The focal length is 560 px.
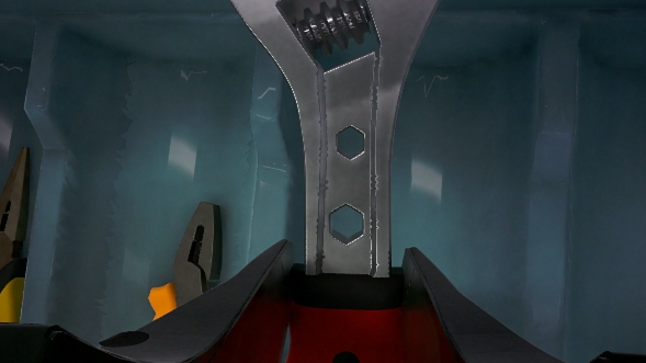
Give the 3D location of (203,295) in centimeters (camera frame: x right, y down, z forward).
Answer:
(-2.3, 2.2, 10.5)

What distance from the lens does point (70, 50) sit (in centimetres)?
28.6

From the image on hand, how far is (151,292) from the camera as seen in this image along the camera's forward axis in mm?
295

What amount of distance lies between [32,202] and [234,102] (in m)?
0.14

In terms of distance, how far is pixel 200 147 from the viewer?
313 mm

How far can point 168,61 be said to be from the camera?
0.32m

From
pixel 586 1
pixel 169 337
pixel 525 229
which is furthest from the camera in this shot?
pixel 525 229

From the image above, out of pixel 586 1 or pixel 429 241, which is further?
pixel 429 241

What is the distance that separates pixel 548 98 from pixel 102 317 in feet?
0.82

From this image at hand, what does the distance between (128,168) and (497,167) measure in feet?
0.65

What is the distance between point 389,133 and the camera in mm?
141

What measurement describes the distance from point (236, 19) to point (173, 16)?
0.104 feet

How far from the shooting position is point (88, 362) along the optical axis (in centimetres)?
4.6

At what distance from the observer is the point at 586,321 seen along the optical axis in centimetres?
24.0

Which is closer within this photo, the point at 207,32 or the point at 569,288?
the point at 569,288

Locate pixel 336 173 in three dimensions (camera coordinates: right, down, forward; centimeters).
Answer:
(0.3, -0.2, 14.5)

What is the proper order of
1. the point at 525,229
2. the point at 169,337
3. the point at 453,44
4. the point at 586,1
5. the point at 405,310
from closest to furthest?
the point at 169,337
the point at 405,310
the point at 586,1
the point at 525,229
the point at 453,44

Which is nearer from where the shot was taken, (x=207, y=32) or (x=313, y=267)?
(x=313, y=267)

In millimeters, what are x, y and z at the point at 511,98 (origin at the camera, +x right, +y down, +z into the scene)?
(86, -38, 253)

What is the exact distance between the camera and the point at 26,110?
0.28 m

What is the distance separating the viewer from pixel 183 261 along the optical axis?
0.961ft

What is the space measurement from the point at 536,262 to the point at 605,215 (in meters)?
0.05

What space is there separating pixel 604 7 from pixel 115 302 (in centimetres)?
27.4
